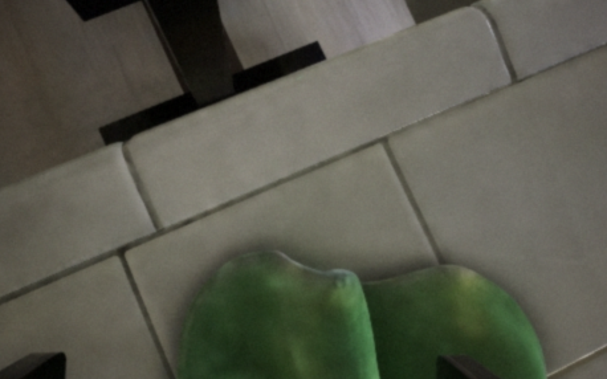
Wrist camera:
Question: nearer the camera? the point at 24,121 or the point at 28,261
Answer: The point at 28,261

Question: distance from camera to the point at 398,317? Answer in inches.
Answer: 5.2 inches

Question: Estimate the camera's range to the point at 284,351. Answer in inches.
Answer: 4.7 inches

